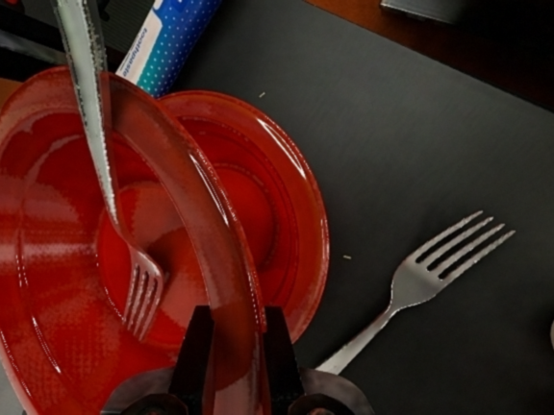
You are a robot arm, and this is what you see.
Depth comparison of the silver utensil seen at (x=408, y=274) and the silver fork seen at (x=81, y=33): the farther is the silver utensil.
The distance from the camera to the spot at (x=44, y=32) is 0.320 metres.
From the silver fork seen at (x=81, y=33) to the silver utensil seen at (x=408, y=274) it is 0.191 metres.
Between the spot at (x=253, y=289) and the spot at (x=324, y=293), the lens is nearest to the spot at (x=253, y=289).
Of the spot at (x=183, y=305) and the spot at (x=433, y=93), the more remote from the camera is the spot at (x=433, y=93).
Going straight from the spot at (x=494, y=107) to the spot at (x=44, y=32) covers 0.458 metres.
